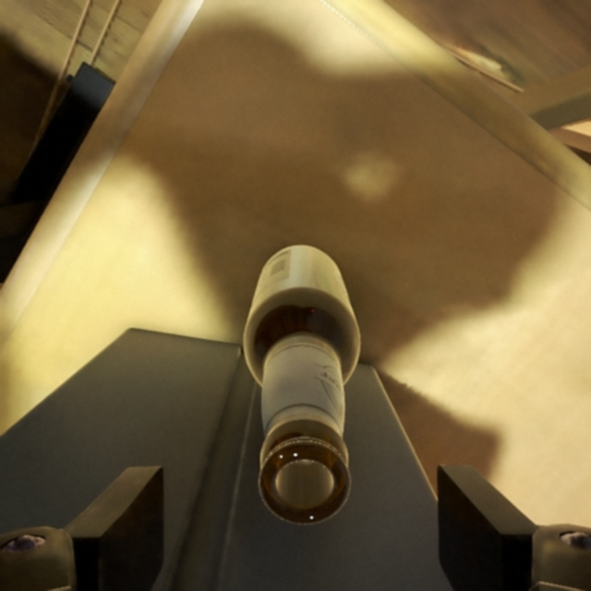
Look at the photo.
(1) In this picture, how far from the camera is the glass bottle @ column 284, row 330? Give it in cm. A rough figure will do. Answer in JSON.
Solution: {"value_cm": 23}
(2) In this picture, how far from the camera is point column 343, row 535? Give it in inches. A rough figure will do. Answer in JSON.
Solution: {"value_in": 8}
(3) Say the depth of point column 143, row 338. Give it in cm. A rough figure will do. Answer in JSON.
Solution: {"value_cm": 36}
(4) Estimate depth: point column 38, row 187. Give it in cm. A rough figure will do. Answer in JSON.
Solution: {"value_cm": 104}
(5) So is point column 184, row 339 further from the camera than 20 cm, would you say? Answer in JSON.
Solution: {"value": true}
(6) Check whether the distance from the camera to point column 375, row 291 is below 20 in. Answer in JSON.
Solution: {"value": true}
